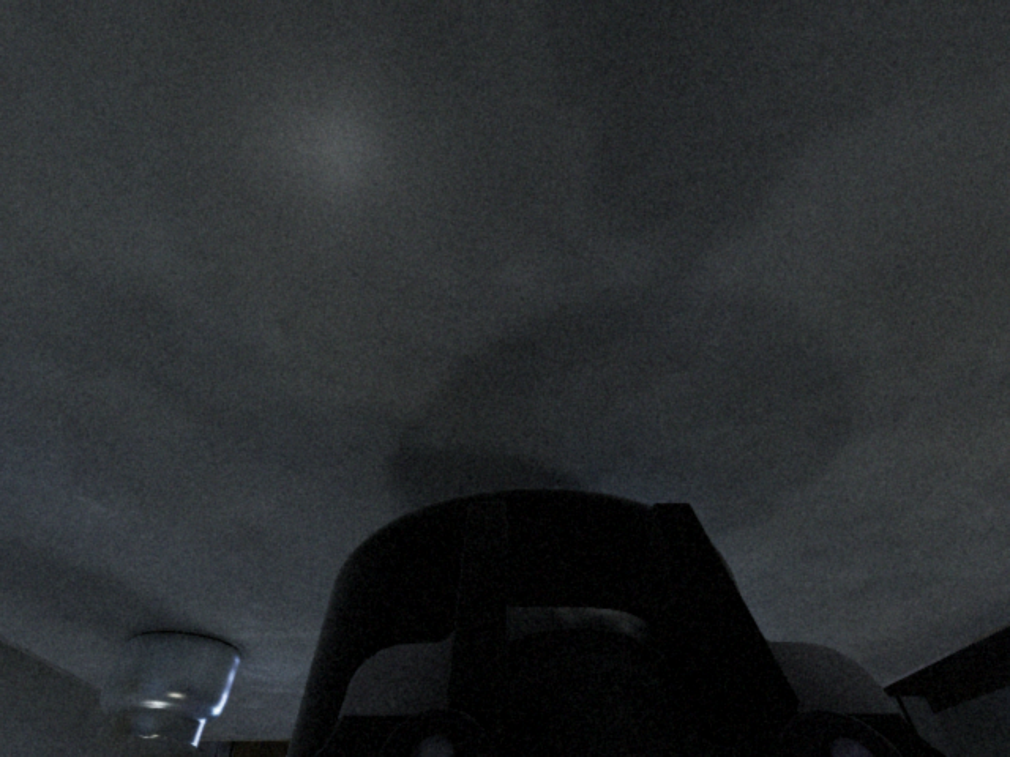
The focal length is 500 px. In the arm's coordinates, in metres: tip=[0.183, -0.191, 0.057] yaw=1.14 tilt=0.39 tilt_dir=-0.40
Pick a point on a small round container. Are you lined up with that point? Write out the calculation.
Small round container: pixel (158, 671)
Spot straight below the gripper: (543, 286)
Offset right in the image ≈ -0.248 m
Offset up in the image ≈ -0.292 m
Image right, in the arm's axes = (cos(yaw), sin(yaw)) = (cos(1.14), sin(1.14)) = (0.418, 0.909)
Image up, in the arm's axes = (-sin(yaw), cos(yaw)) = (-0.909, 0.418)
Move = offset right × image right + offset up × image up = -0.248 × (0.418, 0.909) + (-0.292) × (-0.909, 0.418) = (0.162, -0.347) m
Goal = tip + move = (0.183, -0.191) + (0.162, -0.347) = (0.345, -0.538) m
Distance to move = √(0.162² + (-0.347)²) = 0.383 m
Lined up (within 0.02 m)? 0.383 ≥ 0.02, so no
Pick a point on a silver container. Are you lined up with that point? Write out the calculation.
Silver container: pixel (158, 729)
Spot straight below the gripper: (543, 286)
Offset right in the image ≈ -0.239 m
Offset up in the image ≈ -0.306 m
Image right, in the arm's axes = (cos(yaw), sin(yaw)) = (cos(1.14), sin(1.14)) = (0.418, 0.909)
Image up, in the arm's axes = (-sin(yaw), cos(yaw)) = (-0.909, 0.418)
Move = offset right × image right + offset up × image up = -0.239 × (0.418, 0.909) + (-0.306) × (-0.909, 0.418) = (0.178, -0.345) m
Goal = tip + move = (0.183, -0.191) + (0.178, -0.345) = (0.361, -0.536) m
Distance to move = √(0.178² + (-0.345)²) = 0.388 m
Lined up (within 0.02 m)? 0.388 ≥ 0.02, so no
